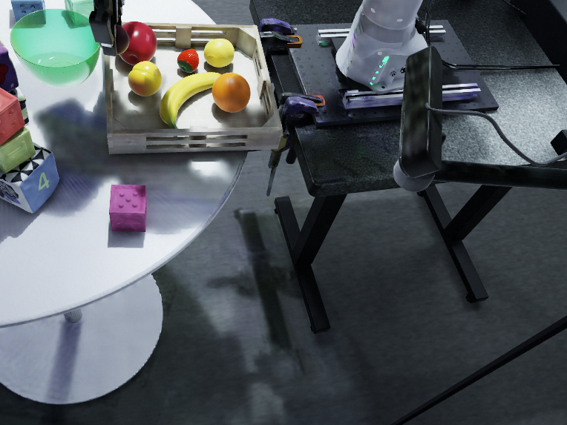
### Give me the range from the camera to the yellow banana at pixel (197, 86). I need it in inches.
I'd say 40.2 inches.

### Give me the range from the camera to the red-orange block at pixel (1, 109). I need it in inches.
I'd say 27.8 inches.

### Give me the range from the camera to the lime green block at pixel (20, 150). I need it in inches.
I'd say 30.6 inches.

### Give me the range from the camera to the green bowl at pixel (48, 33). I need it in inches.
I'd say 39.7 inches.

### Give me the range from the camera to the patterned block at pixel (29, 196). I need it in inches.
I'd say 31.7 inches.

